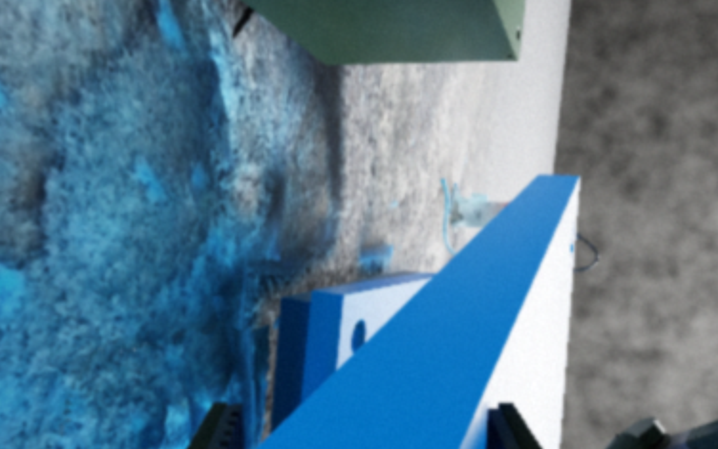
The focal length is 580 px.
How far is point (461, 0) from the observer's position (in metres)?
0.402

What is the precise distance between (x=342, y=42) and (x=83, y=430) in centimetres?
37.2

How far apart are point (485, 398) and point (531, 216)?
217 mm

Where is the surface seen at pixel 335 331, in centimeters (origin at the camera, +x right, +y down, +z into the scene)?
(-2.4, 10.7, 57.3)

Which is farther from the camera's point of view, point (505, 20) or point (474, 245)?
point (505, 20)

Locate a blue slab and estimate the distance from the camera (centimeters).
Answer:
(285,390), 59.9 centimeters

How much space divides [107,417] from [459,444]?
1.258 feet

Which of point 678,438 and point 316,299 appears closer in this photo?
point 316,299

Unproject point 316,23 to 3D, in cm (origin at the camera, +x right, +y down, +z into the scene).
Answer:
(-3.6, -16.5, 47.5)

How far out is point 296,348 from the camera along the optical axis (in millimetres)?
594

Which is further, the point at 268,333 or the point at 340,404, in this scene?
the point at 268,333

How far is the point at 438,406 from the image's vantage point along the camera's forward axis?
12.6cm

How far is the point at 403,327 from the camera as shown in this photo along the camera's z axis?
0.170 meters

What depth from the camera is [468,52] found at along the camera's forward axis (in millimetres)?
500

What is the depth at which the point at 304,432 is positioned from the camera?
0.116 metres

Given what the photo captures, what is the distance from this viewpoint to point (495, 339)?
6.35 inches

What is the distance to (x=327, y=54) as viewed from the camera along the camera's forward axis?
54.9 cm

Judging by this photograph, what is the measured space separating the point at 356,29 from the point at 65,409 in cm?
36.1
